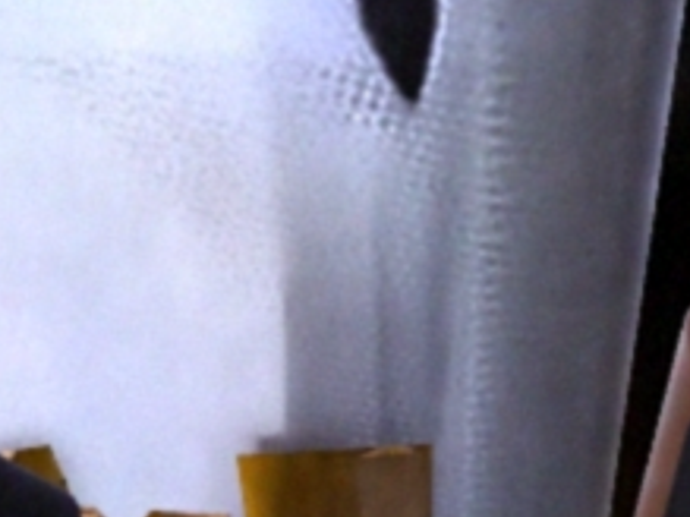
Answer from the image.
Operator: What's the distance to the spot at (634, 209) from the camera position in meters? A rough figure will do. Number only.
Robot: 0.21
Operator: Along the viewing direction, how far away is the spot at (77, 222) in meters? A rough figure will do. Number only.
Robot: 0.20
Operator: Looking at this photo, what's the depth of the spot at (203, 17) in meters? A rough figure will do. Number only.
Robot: 0.18
